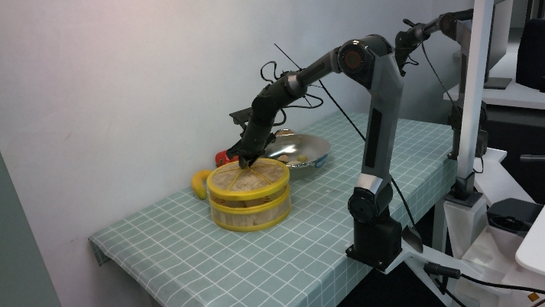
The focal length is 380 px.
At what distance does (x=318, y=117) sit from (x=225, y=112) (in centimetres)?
55.7

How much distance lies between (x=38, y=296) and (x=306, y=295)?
49.1 cm

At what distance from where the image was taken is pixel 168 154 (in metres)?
1.176

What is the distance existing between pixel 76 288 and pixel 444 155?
117.6 cm

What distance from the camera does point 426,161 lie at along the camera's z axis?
1.242m

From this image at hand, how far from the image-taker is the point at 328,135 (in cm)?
154.7

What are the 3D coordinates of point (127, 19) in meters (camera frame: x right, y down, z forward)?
(-0.378, -0.348, 1.002)

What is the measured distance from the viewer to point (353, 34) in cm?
181.4

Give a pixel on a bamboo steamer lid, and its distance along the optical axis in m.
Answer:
(225, 178), 0.999 m

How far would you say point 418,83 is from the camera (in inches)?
98.39

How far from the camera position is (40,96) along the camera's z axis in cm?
88.7

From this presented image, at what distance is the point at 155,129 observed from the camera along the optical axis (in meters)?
1.126

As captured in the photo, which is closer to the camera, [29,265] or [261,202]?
[29,265]

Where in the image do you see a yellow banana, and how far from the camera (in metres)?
(202, 176), 1.239 metres

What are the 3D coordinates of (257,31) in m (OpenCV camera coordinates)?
(-0.051, -0.431, 1.353)

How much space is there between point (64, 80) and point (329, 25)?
43.99 inches

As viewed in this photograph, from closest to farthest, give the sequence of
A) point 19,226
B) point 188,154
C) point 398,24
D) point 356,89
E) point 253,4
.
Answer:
point 19,226
point 188,154
point 253,4
point 356,89
point 398,24

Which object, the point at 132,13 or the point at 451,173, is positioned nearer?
the point at 132,13

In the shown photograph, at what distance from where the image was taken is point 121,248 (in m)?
0.952
